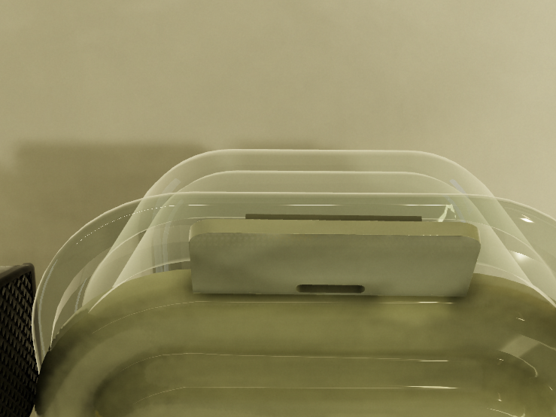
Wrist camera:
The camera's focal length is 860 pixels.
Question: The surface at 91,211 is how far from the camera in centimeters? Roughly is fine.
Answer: 19 cm.

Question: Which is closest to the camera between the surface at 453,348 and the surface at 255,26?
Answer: The surface at 453,348.

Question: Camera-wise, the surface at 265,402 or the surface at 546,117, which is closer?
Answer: The surface at 265,402.

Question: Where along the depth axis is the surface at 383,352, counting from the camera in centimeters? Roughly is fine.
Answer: 14 cm.

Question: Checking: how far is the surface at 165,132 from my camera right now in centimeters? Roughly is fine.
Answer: 18 cm.

